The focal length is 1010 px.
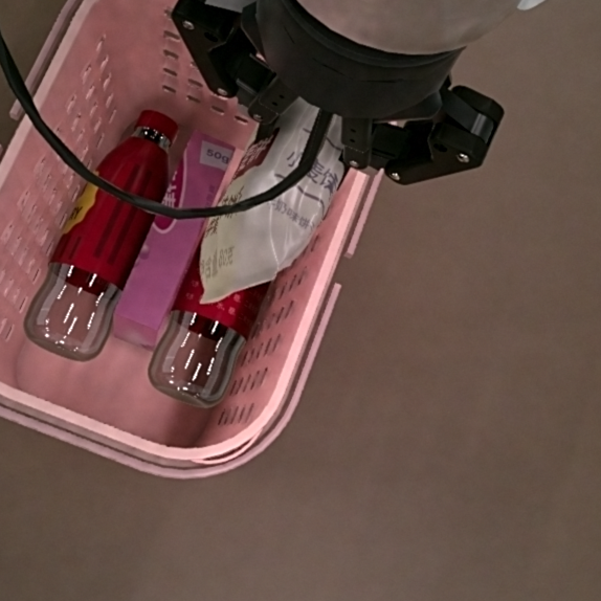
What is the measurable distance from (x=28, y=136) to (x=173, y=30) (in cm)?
14.5

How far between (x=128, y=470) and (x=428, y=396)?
225 mm

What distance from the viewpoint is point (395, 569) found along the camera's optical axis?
0.718 meters

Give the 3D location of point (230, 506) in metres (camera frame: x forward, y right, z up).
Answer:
(0.708, -0.049, -0.144)

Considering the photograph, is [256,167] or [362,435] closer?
[256,167]

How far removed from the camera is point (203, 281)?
502mm

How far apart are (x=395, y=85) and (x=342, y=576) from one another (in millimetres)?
458

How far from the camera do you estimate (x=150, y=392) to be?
28.14 inches

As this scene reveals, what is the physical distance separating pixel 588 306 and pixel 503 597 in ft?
0.769

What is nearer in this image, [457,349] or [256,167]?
[256,167]

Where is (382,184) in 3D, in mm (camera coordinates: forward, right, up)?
(789, 64, 90)

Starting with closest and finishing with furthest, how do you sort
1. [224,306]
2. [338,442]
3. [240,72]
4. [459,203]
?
[240,72] → [224,306] → [338,442] → [459,203]

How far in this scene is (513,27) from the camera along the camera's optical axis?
0.845m

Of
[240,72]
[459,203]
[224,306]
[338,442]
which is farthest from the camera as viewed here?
[459,203]

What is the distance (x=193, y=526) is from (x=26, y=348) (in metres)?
0.169

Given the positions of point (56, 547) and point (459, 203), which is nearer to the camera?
point (56, 547)

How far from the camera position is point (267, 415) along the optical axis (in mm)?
552

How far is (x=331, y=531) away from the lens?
71.6 cm

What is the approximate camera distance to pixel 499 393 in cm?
76.4

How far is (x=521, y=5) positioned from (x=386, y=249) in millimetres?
479

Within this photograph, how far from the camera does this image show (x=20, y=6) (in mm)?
771

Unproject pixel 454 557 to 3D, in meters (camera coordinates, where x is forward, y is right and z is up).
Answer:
(0.728, 0.111, -0.185)

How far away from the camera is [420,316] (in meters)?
0.768
